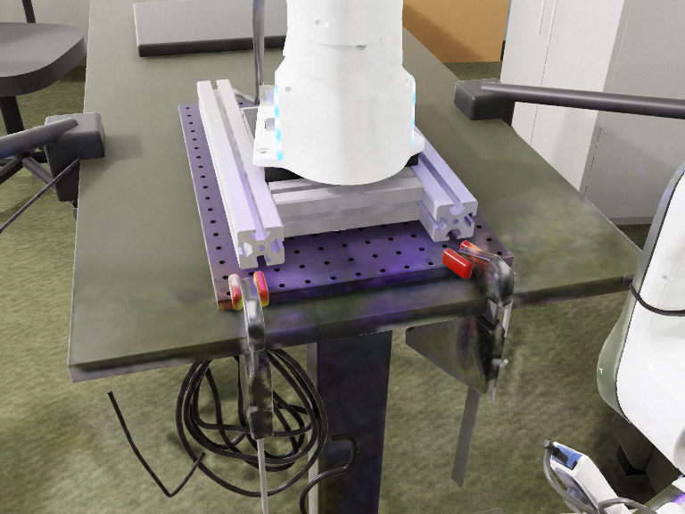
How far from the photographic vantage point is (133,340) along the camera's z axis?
2.024ft

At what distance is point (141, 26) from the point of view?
1.246 meters

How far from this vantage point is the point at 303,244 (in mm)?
722

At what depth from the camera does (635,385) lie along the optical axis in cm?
54.9

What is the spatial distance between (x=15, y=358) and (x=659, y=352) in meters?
1.522

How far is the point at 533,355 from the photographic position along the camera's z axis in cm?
168.1

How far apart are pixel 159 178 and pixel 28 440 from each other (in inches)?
34.75

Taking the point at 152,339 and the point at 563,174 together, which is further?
the point at 563,174

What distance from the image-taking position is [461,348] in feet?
2.383

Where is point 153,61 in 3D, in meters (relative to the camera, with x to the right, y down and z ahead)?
(-0.319, -0.331, 1.171)

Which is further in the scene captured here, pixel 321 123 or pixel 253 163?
pixel 253 163

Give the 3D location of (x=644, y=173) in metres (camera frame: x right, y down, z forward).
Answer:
(0.892, -0.246, 2.048)

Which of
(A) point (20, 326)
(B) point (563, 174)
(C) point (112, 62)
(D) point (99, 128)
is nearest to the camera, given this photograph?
(D) point (99, 128)

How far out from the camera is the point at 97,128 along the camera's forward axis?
34.72 inches

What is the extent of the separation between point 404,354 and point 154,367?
1.117 meters

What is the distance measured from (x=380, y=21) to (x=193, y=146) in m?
0.356

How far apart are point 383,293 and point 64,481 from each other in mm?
995

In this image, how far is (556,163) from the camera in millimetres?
2238

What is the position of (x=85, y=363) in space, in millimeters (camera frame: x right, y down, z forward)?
(-220, 91, 594)

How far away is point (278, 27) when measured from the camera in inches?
49.64

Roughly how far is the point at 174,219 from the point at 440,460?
881mm

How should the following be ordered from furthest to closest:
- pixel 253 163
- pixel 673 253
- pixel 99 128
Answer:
pixel 99 128 → pixel 253 163 → pixel 673 253

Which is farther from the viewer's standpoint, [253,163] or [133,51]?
[133,51]
